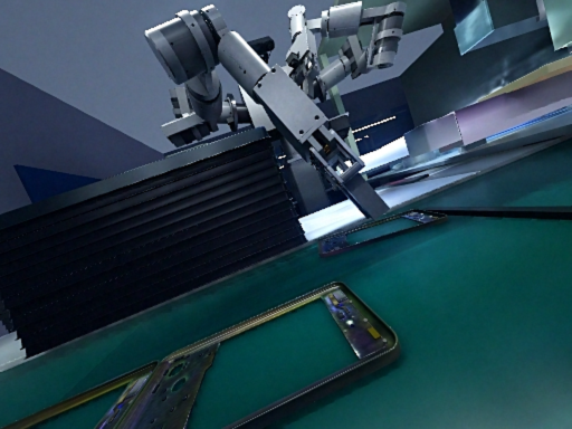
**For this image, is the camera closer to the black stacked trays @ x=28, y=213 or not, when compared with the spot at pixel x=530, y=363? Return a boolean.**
false

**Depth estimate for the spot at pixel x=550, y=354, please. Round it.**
Looks like 0.07 meters.

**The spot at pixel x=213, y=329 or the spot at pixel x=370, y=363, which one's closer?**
The spot at pixel x=370, y=363 is the nearer one.

